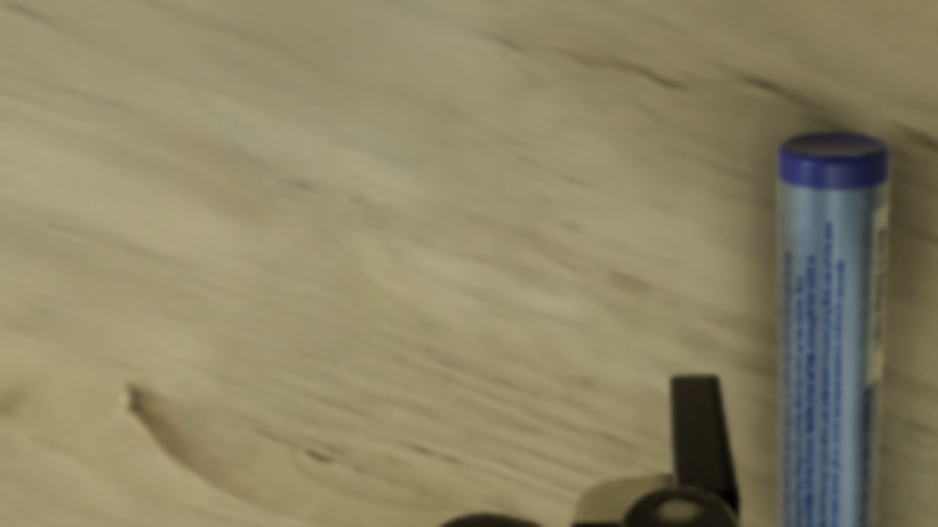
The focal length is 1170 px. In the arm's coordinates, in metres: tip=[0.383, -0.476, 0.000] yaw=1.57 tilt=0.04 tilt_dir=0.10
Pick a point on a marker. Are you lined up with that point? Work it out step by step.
Marker: at (839, 463)
Where the gripper would land: (809, 351)
Error right in the image: about 0.006 m
Error up in the image: about -0.021 m
Image right, in the arm's axes = (cos(yaw), sin(yaw)) = (cos(1.57), sin(1.57)) = (0.001, 1.000)
Image up, in the arm's axes = (-sin(yaw), cos(yaw)) = (-1.000, 0.001)
Move = error right * image right + error up * image up = 0.006 * (0.001, 1.000) + (-0.021) * (-1.000, 0.001) = (0.021, 0.006) m
New position = tip + move = (0.383, -0.476) + (0.021, 0.006) = (0.404, -0.470) m
Distance to move = sqrt(0.021^2 + 0.006^2) = 0.022 m
Lined up (within 0.02 m)? 0.022 >= 0.02, so no
